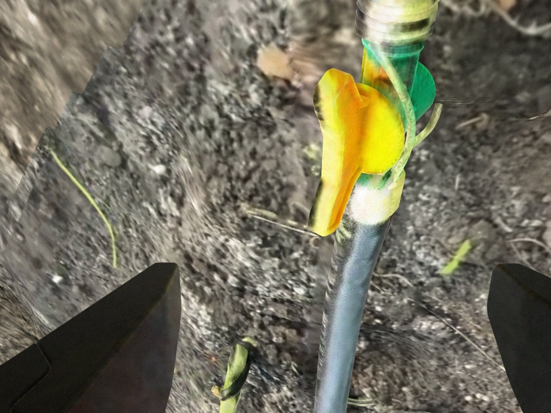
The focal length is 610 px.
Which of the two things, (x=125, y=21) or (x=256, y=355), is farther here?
(x=256, y=355)

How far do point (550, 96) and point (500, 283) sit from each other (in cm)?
12.2

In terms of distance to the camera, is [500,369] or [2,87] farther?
[2,87]

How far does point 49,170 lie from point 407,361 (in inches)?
11.52

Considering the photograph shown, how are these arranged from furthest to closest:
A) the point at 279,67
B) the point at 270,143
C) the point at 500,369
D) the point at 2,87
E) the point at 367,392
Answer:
1. the point at 2,87
2. the point at 367,392
3. the point at 500,369
4. the point at 270,143
5. the point at 279,67

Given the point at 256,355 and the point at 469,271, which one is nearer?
the point at 469,271

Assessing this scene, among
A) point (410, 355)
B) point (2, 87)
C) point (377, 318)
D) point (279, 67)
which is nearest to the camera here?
point (279, 67)

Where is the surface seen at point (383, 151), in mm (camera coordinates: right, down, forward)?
(31, -16, 175)

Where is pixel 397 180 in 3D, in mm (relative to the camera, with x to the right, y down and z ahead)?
(40, -9, 203)

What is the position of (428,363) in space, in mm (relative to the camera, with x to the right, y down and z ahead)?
(90, 92, 359)

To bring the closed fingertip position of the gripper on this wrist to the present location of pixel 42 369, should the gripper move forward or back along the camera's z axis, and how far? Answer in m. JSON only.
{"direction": "back", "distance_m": 0.042}

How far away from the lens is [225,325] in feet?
1.357

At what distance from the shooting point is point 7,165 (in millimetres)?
501

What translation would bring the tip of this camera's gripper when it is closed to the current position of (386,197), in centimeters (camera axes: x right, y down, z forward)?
(2.5, -1.8, 8.5)

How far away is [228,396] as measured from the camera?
1.279 feet

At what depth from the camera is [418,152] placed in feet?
0.798

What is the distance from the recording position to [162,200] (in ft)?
1.271

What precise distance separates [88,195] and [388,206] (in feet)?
0.997

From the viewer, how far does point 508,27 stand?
19.4 centimetres

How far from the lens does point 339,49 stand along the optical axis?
217mm

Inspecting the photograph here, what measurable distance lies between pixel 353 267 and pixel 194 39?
11.3 centimetres

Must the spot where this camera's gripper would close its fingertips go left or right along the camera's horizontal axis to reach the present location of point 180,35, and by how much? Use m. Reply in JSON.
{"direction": "left", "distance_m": 0.050}

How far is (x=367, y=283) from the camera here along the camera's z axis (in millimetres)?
246

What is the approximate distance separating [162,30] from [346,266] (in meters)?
0.128

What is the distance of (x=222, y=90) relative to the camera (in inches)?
10.13

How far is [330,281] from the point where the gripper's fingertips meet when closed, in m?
0.142
